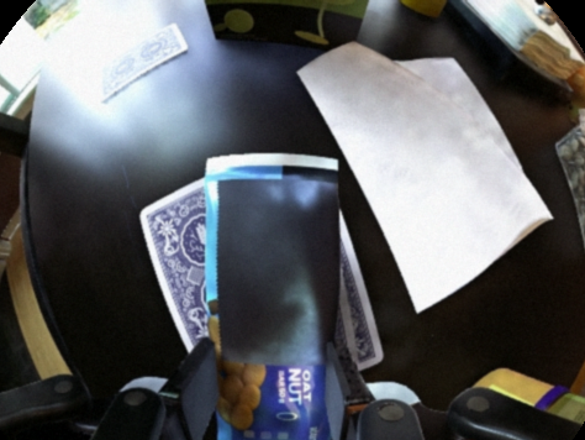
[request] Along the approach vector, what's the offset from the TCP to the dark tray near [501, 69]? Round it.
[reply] 6 centimetres or so.
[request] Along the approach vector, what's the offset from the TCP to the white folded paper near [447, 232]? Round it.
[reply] 4 centimetres or so.
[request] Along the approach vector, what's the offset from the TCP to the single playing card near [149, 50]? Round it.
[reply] 7 centimetres or so.
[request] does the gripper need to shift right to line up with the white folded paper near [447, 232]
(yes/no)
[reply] Yes.
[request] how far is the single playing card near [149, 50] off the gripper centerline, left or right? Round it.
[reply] 12 centimetres to the left to line up with the single playing card near [149, 50].
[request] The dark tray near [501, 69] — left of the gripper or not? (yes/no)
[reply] No.
